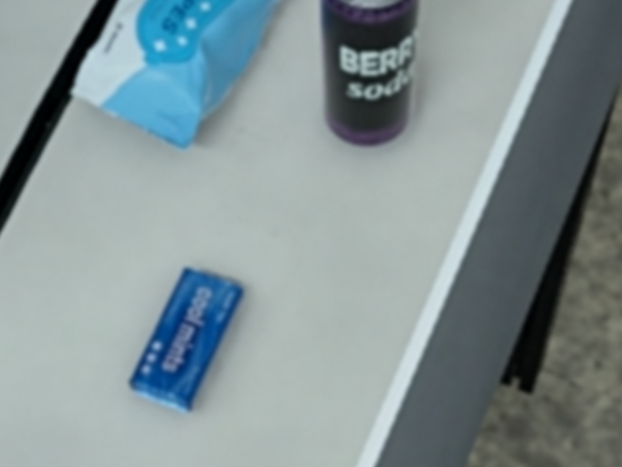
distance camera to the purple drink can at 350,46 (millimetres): 997
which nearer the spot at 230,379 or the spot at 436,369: spot at 436,369
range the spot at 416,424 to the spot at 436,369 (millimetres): 23
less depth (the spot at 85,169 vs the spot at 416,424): spot at 416,424
